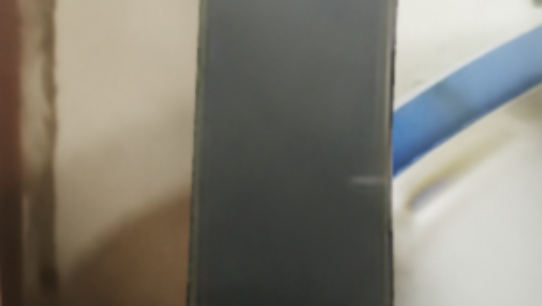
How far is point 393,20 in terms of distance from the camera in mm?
68

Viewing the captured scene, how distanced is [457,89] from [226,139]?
65mm

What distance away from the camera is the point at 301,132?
0.221 feet

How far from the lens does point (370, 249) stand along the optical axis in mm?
68

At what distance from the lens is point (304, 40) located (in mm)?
67

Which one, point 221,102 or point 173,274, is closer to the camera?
point 221,102

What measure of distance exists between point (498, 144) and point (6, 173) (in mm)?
114

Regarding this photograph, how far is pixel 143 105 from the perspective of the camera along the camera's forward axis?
11.5cm

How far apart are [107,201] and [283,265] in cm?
6.4

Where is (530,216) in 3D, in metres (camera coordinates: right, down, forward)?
(0.051, 0.013, 0.090)

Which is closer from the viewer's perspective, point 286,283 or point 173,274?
point 286,283

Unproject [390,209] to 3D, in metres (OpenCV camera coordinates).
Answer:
(0.018, 0.009, 0.069)

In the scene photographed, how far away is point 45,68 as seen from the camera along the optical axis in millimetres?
106

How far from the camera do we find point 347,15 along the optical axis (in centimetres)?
6.7

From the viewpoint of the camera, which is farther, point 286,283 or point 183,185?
point 183,185

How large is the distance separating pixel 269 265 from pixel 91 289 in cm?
6.7

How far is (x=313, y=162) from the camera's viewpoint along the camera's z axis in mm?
68
